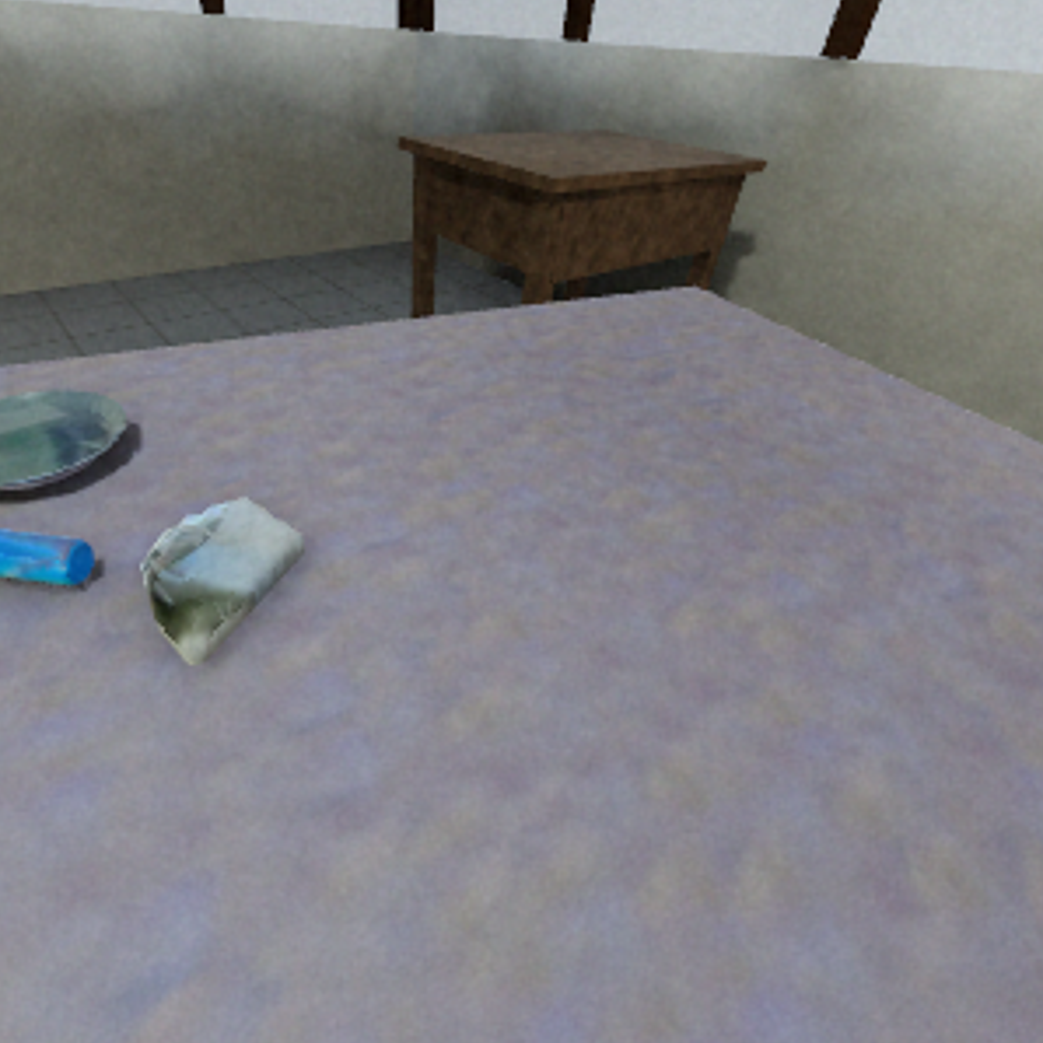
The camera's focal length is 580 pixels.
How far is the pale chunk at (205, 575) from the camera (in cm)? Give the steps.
Actual size ≈ 6.3 cm
Opposite edges: (157, 624), (269, 512)
Size in pixels = √((269 − 157)² + (624 − 512)²) = 158 px
Distance = focal length × actual size / size in pixels = 580 × 6.3 / 158 = 23.1 cm
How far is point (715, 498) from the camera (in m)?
0.29
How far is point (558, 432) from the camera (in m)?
0.33
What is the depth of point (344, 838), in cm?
15.9
